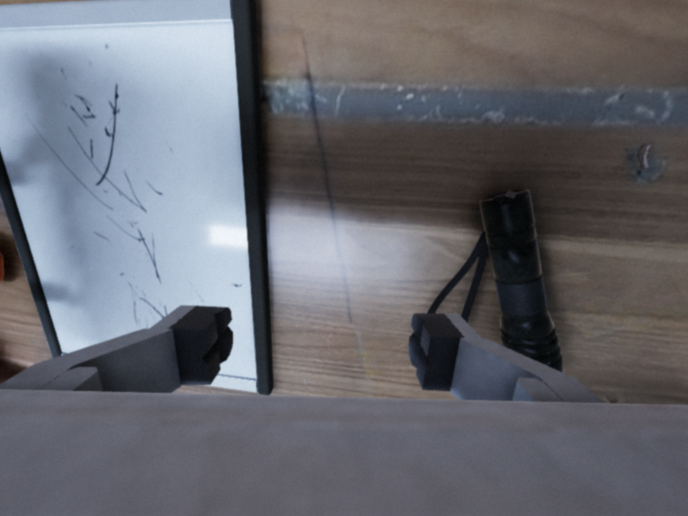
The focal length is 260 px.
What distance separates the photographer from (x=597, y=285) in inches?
6.77

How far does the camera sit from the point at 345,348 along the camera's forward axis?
0.211m

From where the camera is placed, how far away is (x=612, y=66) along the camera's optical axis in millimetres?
142

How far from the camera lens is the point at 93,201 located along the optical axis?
19.8cm

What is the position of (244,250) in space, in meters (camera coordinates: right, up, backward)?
(-0.072, 0.006, -0.192)

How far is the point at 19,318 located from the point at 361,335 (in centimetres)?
32.7

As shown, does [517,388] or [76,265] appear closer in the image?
[517,388]

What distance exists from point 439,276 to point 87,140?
0.868ft

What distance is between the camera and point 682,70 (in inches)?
5.44

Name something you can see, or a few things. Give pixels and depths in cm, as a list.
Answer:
- black flashlight (524, 334): 15.9 cm

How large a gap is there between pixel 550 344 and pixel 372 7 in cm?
22.2

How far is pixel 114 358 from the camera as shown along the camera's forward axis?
59mm

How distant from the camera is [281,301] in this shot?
0.683ft

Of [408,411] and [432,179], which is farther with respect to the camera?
[432,179]

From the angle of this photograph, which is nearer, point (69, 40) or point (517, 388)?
point (517, 388)

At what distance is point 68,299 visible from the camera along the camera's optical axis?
22.8 centimetres

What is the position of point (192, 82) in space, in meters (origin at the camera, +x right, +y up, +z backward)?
(-0.094, 0.110, -0.165)

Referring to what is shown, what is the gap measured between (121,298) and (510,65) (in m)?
0.320
